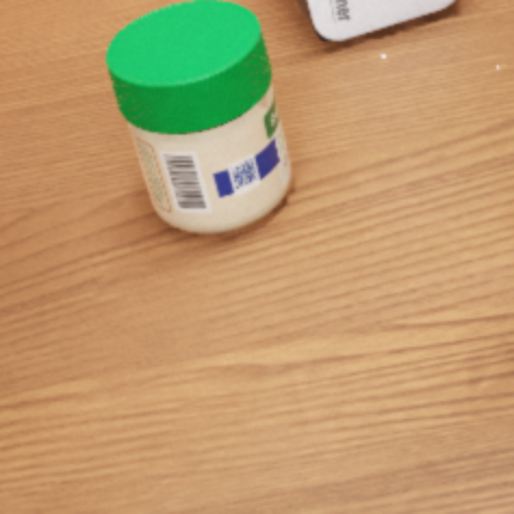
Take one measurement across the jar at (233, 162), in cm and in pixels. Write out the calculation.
True size ~ 6.2 cm
Opposite edges: (147, 186), (285, 148)
Apparent size = sqrt((285 - 147)**2 + (186 - 148)**2) = 143 px
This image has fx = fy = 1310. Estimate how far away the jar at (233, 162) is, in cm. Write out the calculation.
Distance from the camera = focal length * true size / apparent size = 1310 * 6.2 / 143 = 56.8 cm
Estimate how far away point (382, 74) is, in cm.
66.0
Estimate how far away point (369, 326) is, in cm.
51.7
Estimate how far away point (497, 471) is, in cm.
45.2
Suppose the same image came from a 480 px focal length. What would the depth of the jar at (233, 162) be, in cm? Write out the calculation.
Distance from the camera = focal length * true size / apparent size = 480 * 6.2 / 143 = 20.8 cm
